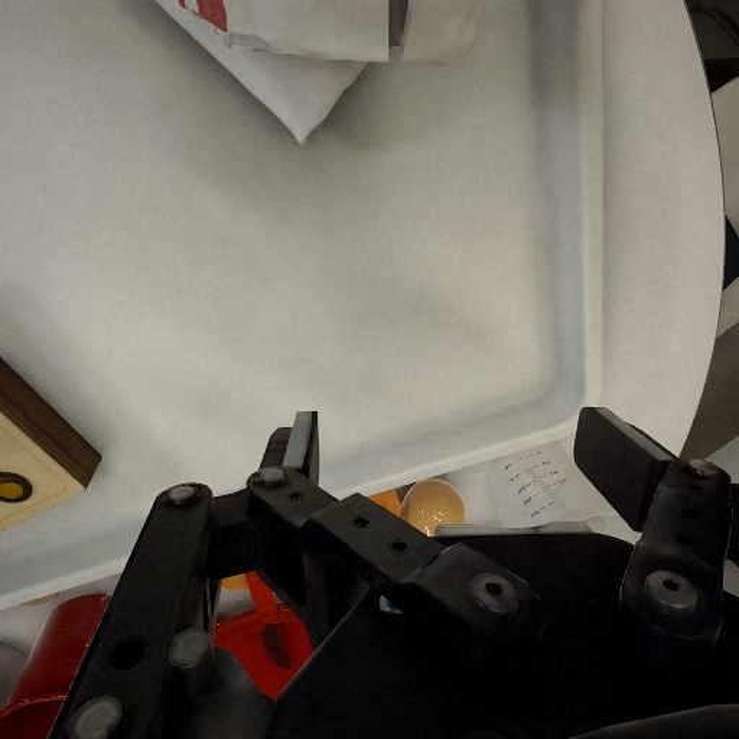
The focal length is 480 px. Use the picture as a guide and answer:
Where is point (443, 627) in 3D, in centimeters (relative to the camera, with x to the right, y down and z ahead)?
(1.0, 3.6, 6.6)

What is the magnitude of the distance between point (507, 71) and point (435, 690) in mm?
268

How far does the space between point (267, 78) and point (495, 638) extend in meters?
0.220

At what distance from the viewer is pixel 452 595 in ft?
0.218

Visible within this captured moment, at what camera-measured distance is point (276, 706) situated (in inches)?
2.47

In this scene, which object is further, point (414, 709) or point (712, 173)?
point (712, 173)

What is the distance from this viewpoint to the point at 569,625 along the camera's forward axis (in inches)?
2.83

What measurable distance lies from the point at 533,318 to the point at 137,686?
0.295 m

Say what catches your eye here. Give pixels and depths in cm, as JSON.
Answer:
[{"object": "red-handled knife", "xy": [267, 599], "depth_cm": 35.0}]

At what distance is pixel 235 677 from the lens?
0.069 m

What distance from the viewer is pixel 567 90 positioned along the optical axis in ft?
0.758

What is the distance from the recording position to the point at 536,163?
26.4 cm

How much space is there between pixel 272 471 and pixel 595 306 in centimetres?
24.3

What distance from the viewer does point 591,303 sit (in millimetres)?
282

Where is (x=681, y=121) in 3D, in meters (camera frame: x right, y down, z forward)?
(0.178, -0.141, 0.271)

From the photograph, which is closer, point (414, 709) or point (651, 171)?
point (414, 709)

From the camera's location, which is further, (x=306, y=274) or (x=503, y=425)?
(x=503, y=425)

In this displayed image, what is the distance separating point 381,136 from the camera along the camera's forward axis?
245 mm
